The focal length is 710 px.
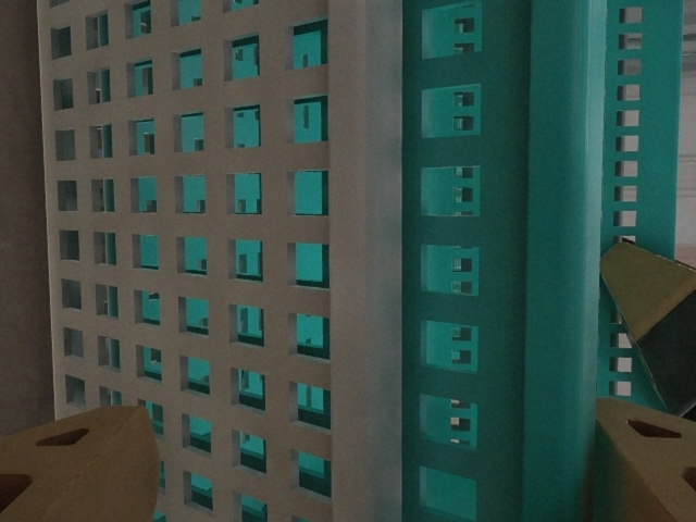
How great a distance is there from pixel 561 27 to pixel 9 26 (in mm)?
132

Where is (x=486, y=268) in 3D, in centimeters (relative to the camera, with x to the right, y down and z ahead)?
(1.8, 0.1, 9.3)

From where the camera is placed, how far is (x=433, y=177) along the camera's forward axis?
0.32 meters

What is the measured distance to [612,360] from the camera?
1.042 feet

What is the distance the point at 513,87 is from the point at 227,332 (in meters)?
0.06

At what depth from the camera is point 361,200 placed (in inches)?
3.23

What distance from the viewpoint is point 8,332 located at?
0.16 m

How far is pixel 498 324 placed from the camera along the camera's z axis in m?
0.09

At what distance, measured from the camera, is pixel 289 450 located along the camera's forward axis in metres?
0.11

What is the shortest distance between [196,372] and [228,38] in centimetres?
9.7

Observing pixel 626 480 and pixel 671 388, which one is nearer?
pixel 626 480

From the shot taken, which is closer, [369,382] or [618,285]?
[369,382]

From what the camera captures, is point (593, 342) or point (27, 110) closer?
point (593, 342)

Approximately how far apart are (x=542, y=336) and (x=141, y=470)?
56 mm

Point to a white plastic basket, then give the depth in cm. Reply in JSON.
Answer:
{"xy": [369, 436], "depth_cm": 8.5}

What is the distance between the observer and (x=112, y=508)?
3.40 inches

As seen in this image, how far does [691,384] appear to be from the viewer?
0.28 meters

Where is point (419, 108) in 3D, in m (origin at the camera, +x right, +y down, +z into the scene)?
(0.010, -0.021, 0.098)
